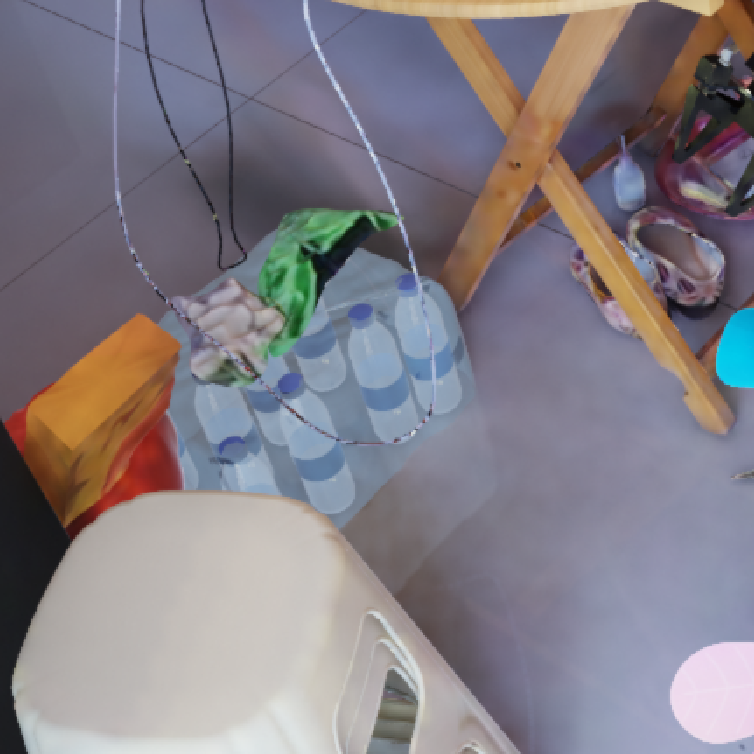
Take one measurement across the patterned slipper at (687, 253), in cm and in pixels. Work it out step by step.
Actual size: about 8.0 cm
Edges: (657, 274), (709, 239)
Apparent size = sqrt((709 - 657)^2 + (274 - 239)^2) = 63 px
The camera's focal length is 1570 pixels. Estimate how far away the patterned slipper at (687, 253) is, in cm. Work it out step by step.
Distance = focal length * actual size / apparent size = 1570 * 8.0 / 63 = 199.4 cm
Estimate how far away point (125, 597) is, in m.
1.064
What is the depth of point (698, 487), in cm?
173.3
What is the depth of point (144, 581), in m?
1.071
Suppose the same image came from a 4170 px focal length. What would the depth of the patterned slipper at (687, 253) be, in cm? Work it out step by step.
Distance = focal length * actual size / apparent size = 4170 * 8.0 / 63 = 529.5 cm
